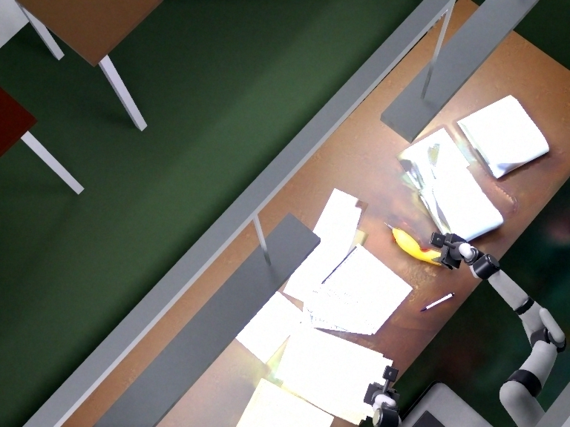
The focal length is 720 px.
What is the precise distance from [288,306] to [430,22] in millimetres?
1302

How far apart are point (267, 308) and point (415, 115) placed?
0.893 m

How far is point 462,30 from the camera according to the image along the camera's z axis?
2.056m

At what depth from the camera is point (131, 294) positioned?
338.3cm

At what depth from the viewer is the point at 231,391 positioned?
2428 millimetres

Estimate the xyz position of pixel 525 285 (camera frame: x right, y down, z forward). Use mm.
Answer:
(1098, 331, 3316)

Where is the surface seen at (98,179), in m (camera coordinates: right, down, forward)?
(-0.915, -0.169, 3.555)

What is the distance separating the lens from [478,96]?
106.05 inches

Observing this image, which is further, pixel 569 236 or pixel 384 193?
pixel 569 236

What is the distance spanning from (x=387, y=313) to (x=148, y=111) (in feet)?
5.851

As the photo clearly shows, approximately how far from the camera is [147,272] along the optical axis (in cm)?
341.0

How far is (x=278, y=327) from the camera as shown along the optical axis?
8.137ft

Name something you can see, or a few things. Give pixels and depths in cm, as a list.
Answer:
- white printed sheet (378, 288): 250.1 cm

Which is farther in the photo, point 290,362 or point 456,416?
point 456,416

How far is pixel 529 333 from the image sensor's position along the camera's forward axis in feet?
7.227

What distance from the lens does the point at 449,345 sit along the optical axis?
325.4 cm

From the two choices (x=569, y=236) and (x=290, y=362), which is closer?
(x=290, y=362)

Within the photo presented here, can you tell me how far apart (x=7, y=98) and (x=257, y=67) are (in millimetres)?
1336
